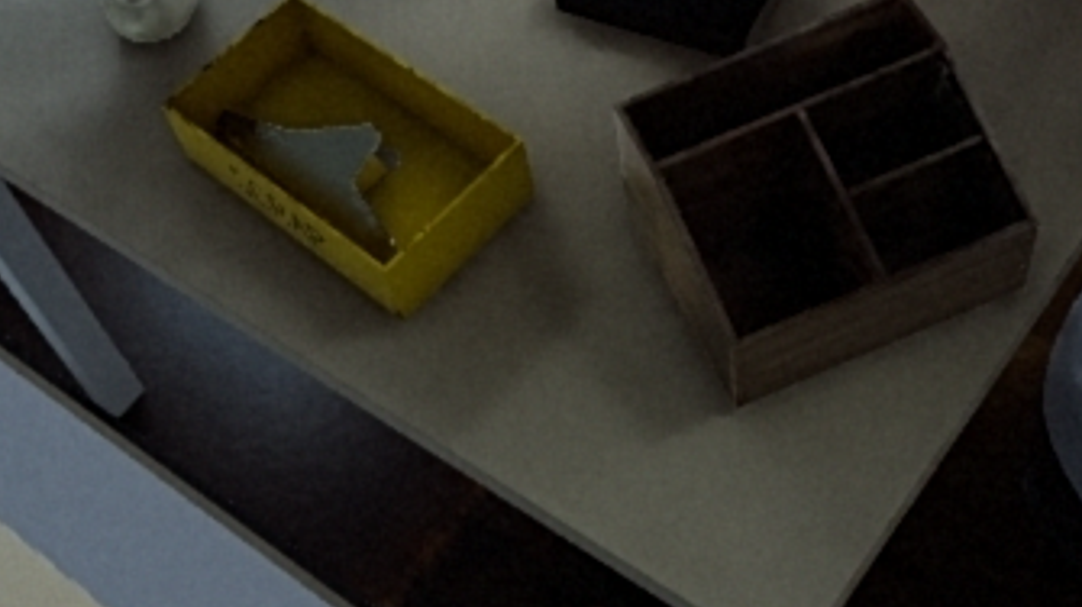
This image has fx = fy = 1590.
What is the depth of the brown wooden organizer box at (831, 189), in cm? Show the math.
Physical size ~ 21.4 cm
Opposite edges: (655, 264), (987, 124)
Apparent size = sqrt((987 - 655)**2 + (264 - 124)**2) = 360 px
Distance from the camera = focal length * physical size / apparent size = 1590 * 21.4 / 360 = 94.5 cm
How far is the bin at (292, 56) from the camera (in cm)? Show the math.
Physical size ~ 14.0 cm
Opposite edges: (287, 228), (410, 67)
Apparent size = sqrt((410 - 287)**2 + (228 - 67)**2) = 203 px
Distance from the camera = focal length * physical size / apparent size = 1590 * 14.0 / 203 = 109.7 cm
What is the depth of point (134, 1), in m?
1.192
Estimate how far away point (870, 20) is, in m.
0.986
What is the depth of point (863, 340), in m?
0.960
